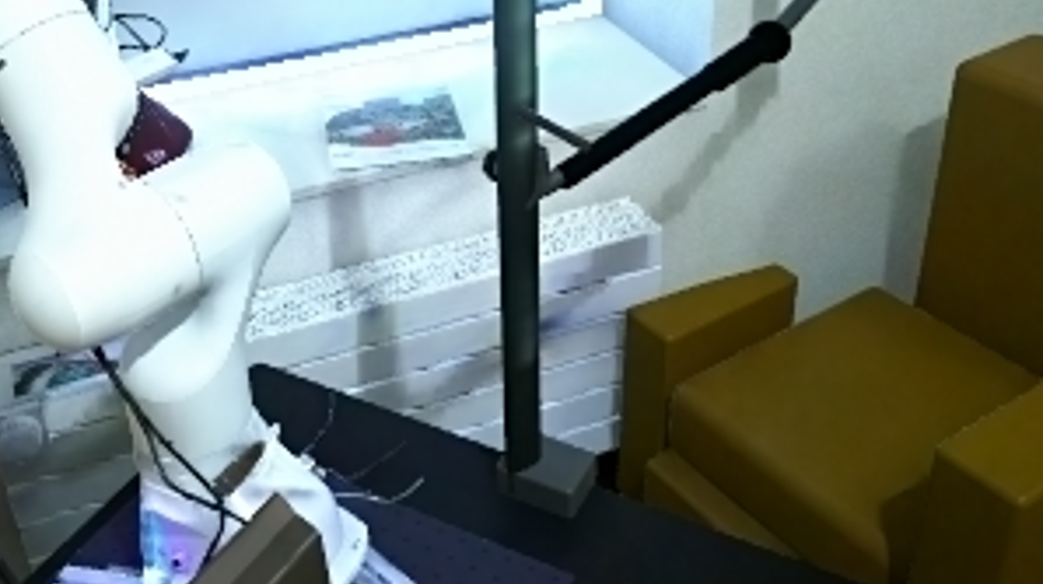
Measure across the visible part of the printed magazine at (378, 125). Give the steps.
True size ≈ 21.9 cm
Edges: (325, 132), (458, 117)
Apparent size = √((458 − 325)² + (132 − 117)²) = 134 px
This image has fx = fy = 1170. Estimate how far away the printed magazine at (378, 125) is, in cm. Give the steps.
Depth = focal length × true size / apparent size = 1170 × 21.9 / 134 = 191.2 cm
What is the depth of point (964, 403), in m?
1.756
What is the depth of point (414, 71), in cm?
210.4
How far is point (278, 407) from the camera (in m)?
1.395
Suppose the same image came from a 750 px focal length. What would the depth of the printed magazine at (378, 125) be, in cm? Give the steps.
Depth = focal length × true size / apparent size = 750 × 21.9 / 134 = 122.6 cm
